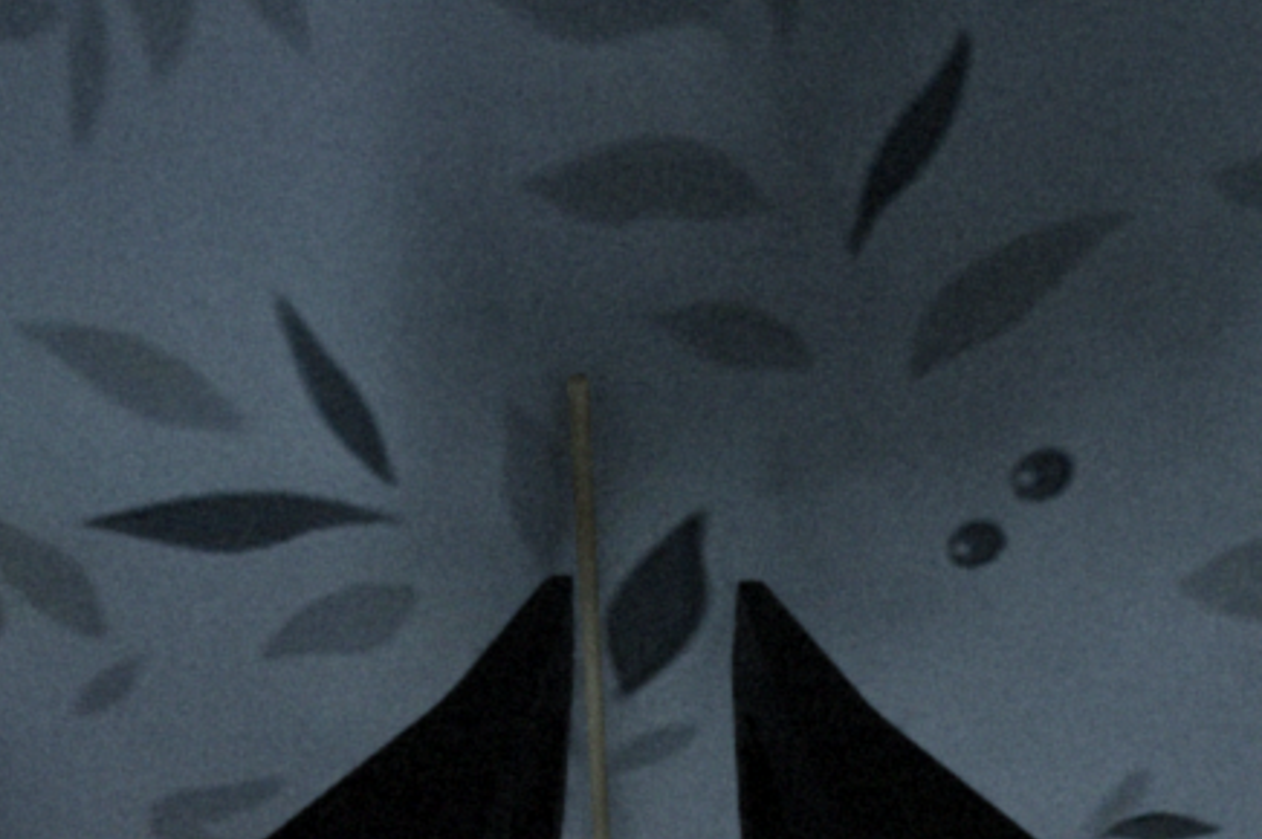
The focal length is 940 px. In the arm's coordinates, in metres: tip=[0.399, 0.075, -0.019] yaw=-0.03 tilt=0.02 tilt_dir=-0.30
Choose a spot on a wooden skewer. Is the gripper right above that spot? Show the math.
Wooden skewer: at (580, 464)
Going straight down, the gripper lands at: (651, 505)
Error right in the image ≈ -0.010 m
Error up in the image ≈ 0.010 m
Image right, in the arm's axes = (cos(yaw), sin(yaw)) = (cos(-0.03), sin(-0.03)) = (1.000, -0.030)
Image up, in the arm's axes = (-sin(yaw), cos(yaw)) = (0.030, 1.000)
Move = error right * image right + error up * image up = -0.010 * (1.000, -0.030) + 0.010 * (0.030, 1.000) = (-0.010, 0.010) m
Target = tip + move = (0.399, 0.075) + (-0.010, 0.010) = (0.389, 0.085) m
Length of the move = sqrt((-0.010)^2 + 0.010^2) = 0.014 m
Lined up (within 0.02 m)? 0.014 < 0.02, so yes
